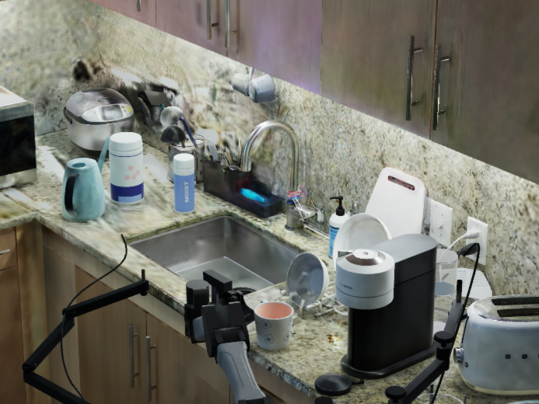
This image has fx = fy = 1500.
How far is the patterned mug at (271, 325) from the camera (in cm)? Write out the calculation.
Physical span ≈ 12.8 cm
Opposite edges: (269, 349), (275, 301)
Span in the image = sqrt((275 - 269)^2 + (349 - 301)^2) = 48 px
Distance from the camera = focal length * physical span / span in the image = 1500 * 12.8 / 48 = 400.0 cm
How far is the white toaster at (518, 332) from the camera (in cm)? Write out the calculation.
Physical span ≈ 24.2 cm
Opposite edges: (518, 294), (518, 394)
Span in the image = 394 - 294 = 100 px
Distance from the camera = focal length * physical span / span in the image = 1500 * 24.2 / 100 = 363.0 cm
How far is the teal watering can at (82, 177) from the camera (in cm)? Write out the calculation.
Physical span ≈ 11.3 cm
Opposite edges: (63, 176), (101, 179)
Span in the image = sqrt((101 - 63)^2 + (179 - 176)^2) = 38 px
Distance from the camera = focal length * physical span / span in the image = 1500 * 11.3 / 38 = 446.1 cm
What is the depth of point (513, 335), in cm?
352.7
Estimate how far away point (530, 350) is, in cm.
354.1
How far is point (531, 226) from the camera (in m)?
3.767
